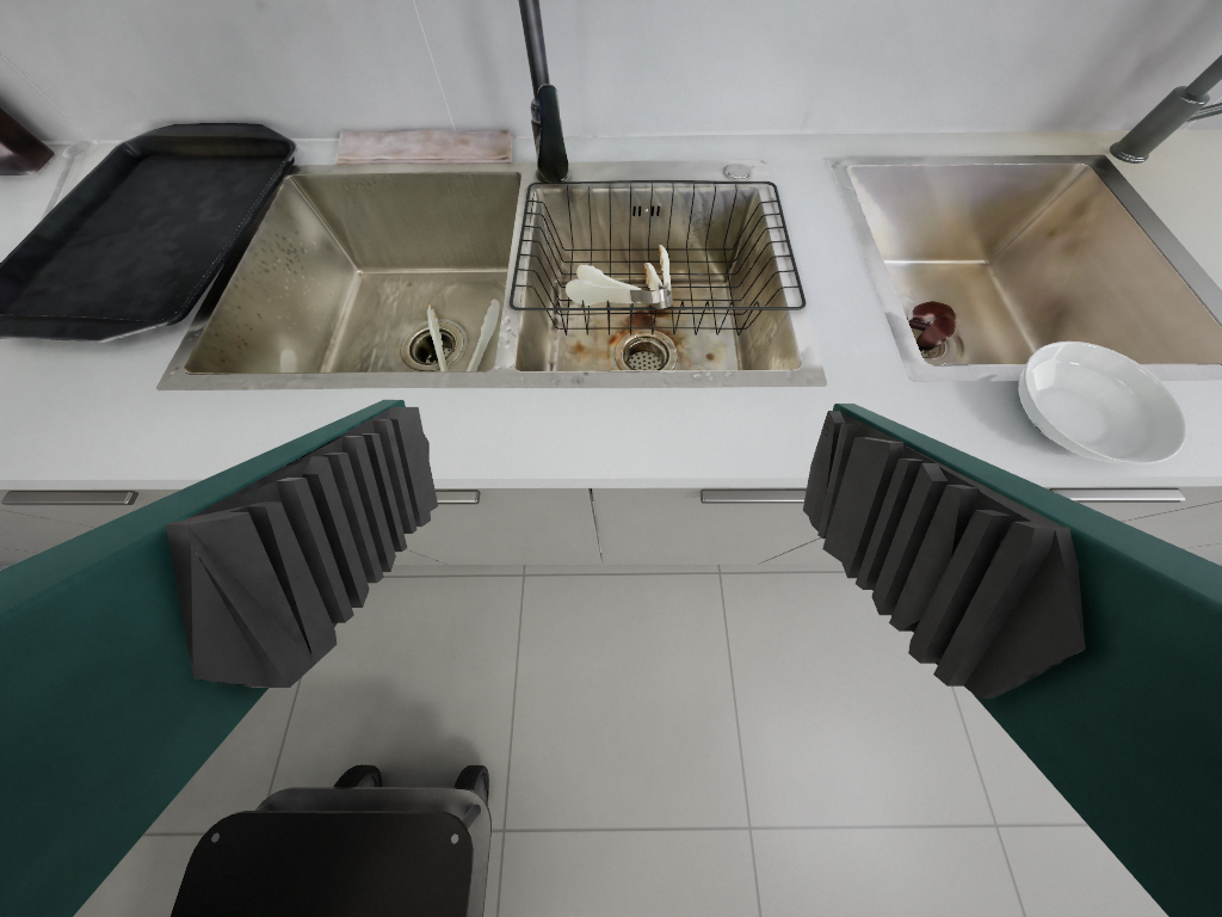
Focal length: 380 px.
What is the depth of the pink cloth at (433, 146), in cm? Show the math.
Physical span ~ 27.7 cm
Edges: (339, 147), (511, 146)
Span in the image = sqrt((511 - 339)**2 + (147 - 146)**2) = 172 px
Distance = focal length * physical span / span in the image = 380 * 27.7 / 172 = 61.2 cm
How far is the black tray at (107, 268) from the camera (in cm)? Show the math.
Physical span ~ 43.2 cm
Edges: (42, 340), (258, 124)
Span in the image = sqrt((258 - 42)**2 + (340 - 124)**2) = 305 px
Distance = focal length * physical span / span in the image = 380 * 43.2 / 305 = 53.8 cm
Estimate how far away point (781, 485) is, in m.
0.413
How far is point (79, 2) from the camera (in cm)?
49.3
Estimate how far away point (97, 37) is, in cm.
52.2
